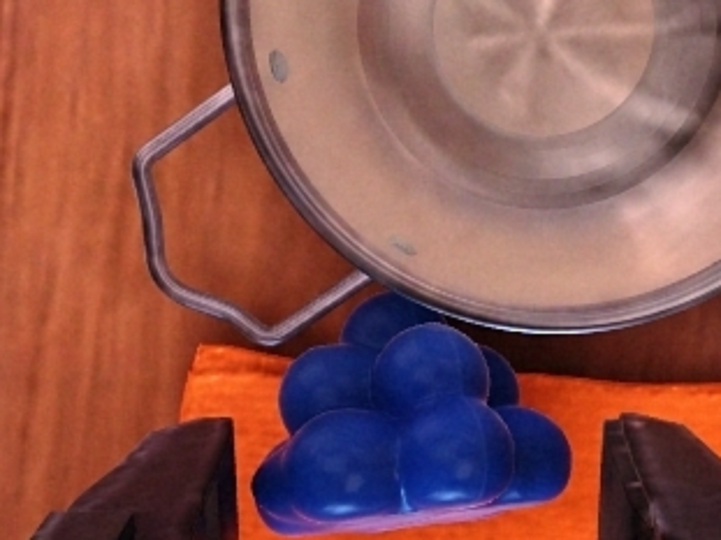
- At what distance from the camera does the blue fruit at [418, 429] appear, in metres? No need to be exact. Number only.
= 0.17
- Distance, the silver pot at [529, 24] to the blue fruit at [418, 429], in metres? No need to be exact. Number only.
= 0.08
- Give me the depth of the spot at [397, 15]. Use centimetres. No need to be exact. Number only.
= 21
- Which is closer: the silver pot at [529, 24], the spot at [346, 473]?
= spot at [346, 473]
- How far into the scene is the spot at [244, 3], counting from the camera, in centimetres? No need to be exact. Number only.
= 19
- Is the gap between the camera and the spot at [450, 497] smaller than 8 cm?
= nope
